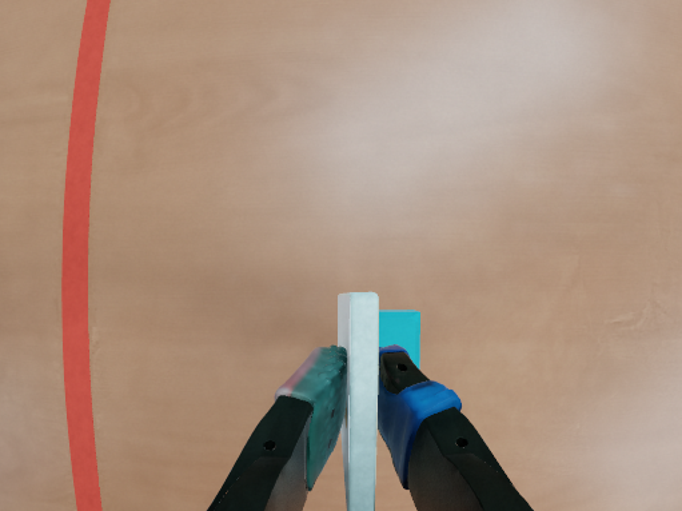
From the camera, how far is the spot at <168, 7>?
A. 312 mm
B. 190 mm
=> A.
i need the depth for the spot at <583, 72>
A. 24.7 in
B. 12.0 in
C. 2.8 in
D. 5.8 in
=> B.
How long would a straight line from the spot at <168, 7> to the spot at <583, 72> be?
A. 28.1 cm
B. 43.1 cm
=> A.
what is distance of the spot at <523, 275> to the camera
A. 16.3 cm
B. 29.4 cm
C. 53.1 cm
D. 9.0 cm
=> B.
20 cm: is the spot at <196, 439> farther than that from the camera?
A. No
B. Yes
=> B.
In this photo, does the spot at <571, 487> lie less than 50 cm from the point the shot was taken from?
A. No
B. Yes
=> B.
